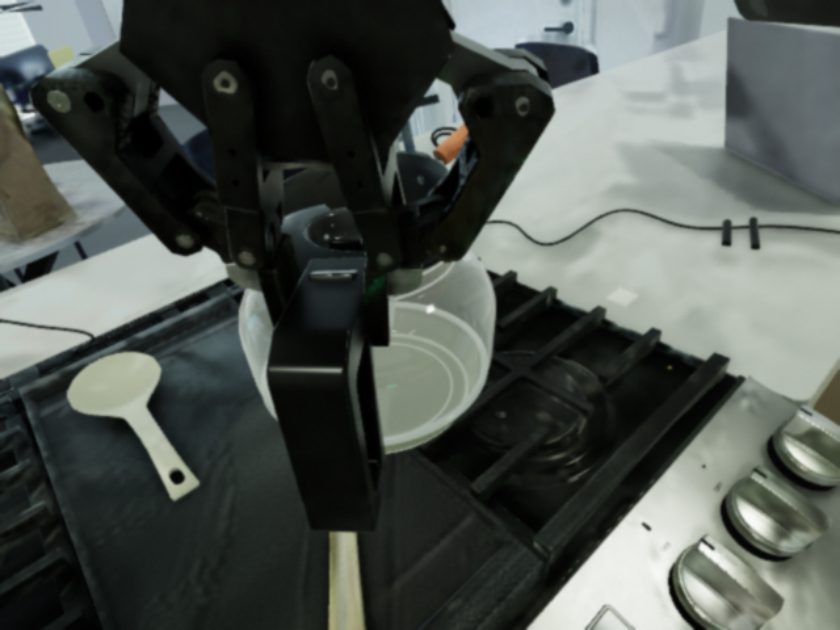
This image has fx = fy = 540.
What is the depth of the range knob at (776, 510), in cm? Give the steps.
Actual size ≈ 4.5 cm
Edges: (751, 543), (794, 489)
Size in pixels = √((794 − 751)² + (543 − 489)²) = 69 px
Distance = focal length × actual size ÷ size in pixels = 540 × 4.5 ÷ 69 = 35.2 cm
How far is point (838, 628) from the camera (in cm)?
33.3
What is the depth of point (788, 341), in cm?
51.8
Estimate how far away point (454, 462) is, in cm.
47.5
